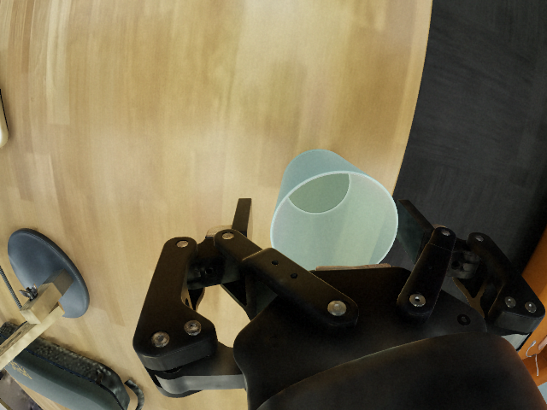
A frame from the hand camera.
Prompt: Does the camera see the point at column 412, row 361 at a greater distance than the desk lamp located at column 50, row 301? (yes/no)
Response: no

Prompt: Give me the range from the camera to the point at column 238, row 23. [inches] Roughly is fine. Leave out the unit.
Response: 7

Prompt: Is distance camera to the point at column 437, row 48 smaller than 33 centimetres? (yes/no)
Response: no

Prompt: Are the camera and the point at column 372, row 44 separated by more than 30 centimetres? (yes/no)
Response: no

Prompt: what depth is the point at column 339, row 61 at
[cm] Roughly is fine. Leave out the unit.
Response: 19

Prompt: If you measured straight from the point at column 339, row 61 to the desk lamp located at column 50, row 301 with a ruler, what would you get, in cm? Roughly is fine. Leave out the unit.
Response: 37

